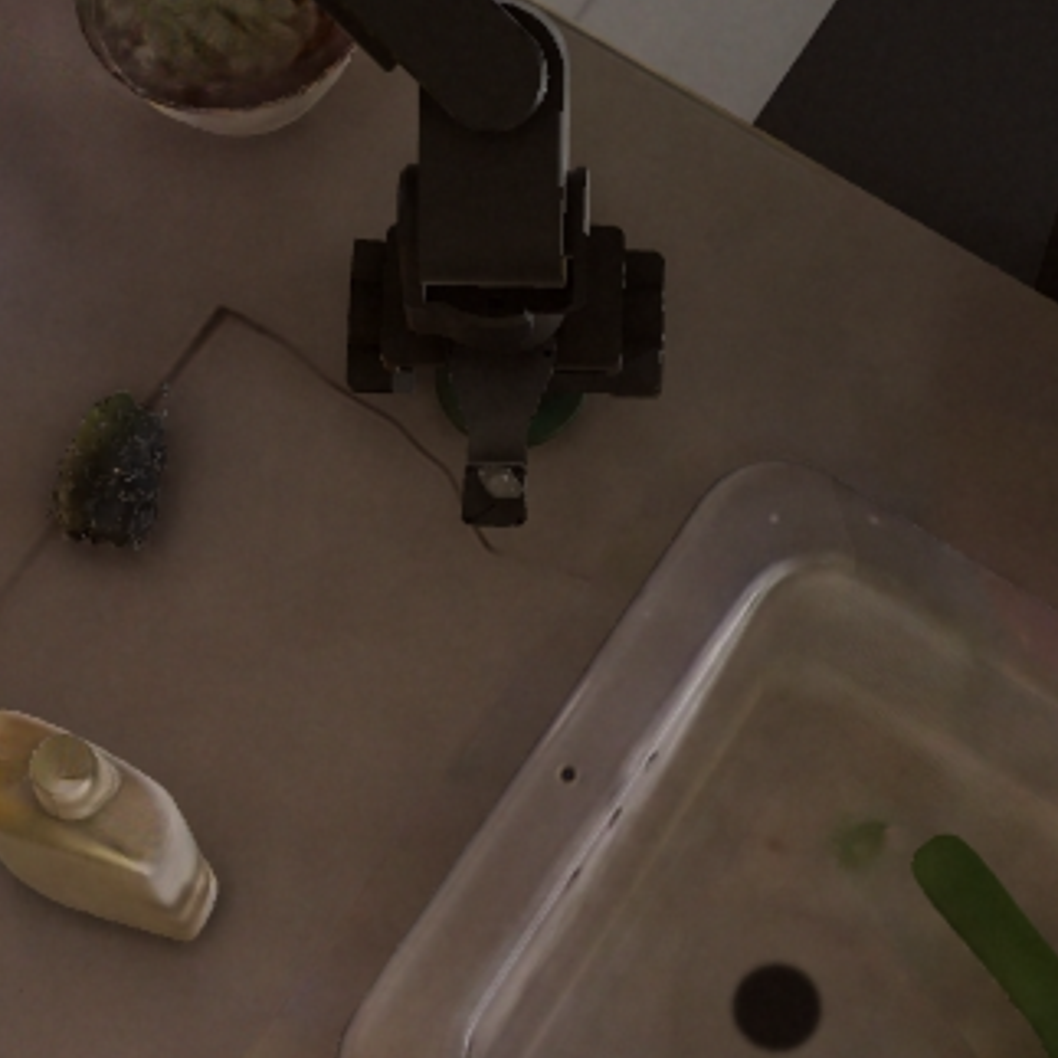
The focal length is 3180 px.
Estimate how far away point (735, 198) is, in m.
1.478
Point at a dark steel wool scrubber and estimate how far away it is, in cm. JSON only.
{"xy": [122, 437], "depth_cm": 141.2}
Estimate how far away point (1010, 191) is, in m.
2.111
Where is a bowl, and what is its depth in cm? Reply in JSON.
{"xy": [230, 119], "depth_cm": 143.6}
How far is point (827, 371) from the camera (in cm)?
144.5
